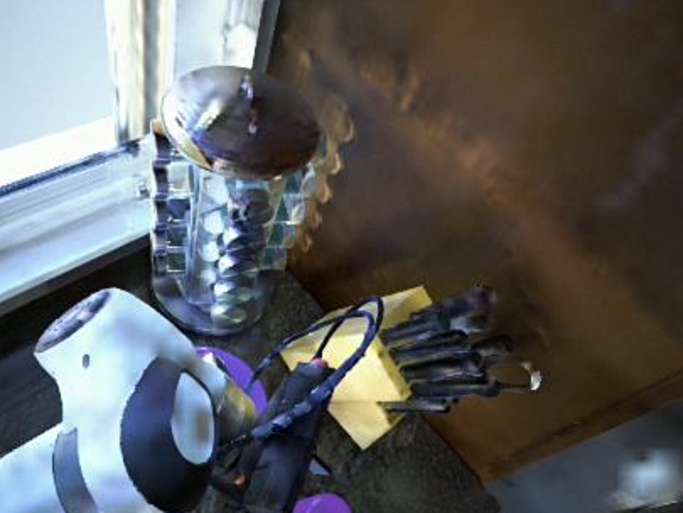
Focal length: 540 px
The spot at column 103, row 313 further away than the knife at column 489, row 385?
no
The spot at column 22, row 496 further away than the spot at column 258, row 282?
no
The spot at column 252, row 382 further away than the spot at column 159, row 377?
yes
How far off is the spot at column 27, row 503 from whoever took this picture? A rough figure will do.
The camera is 13 inches from the spot at column 27, row 503.
